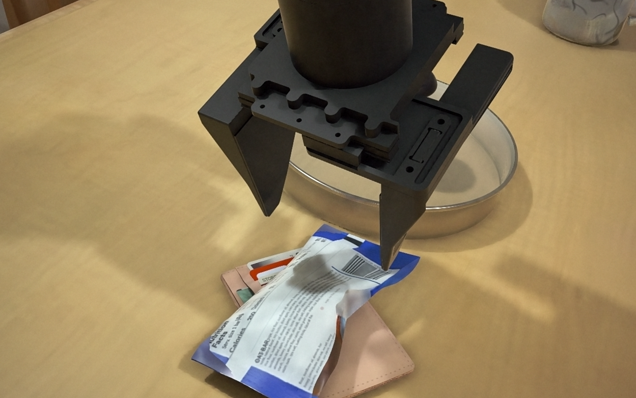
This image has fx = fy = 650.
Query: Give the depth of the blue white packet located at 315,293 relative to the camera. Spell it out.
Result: Thirty-seven centimetres
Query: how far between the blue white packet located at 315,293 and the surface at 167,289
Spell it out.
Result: Ten centimetres
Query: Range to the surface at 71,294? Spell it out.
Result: Thirty-nine centimetres
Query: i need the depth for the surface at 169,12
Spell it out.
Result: Seventy-two centimetres
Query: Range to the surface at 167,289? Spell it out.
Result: Forty-one centimetres
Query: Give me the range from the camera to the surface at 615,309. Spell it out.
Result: Forty-four centimetres
